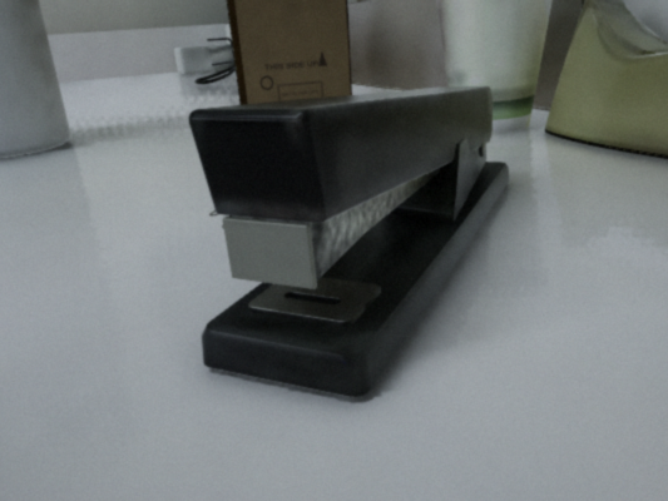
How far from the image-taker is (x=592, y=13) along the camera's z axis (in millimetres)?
307

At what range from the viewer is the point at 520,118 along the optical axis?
359mm

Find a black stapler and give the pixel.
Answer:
[387,170]

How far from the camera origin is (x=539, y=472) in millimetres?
90

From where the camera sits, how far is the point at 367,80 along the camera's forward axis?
714mm

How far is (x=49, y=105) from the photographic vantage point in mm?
420

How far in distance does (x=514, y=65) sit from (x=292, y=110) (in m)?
0.28

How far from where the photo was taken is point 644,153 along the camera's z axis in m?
0.28

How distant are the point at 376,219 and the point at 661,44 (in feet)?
0.84

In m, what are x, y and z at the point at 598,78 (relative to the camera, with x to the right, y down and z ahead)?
(0.143, -0.093, 0.301)

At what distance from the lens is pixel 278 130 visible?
0.323ft

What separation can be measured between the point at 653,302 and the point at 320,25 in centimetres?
24.8

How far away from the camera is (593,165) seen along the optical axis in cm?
26.7

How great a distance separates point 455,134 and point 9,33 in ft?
1.13

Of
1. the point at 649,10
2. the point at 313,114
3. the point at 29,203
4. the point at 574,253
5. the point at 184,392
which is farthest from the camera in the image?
the point at 649,10

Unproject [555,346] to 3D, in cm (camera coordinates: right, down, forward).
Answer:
(5.0, 2.1, 12.4)

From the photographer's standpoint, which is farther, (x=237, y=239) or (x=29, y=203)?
(x=29, y=203)

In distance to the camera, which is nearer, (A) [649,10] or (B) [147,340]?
(B) [147,340]
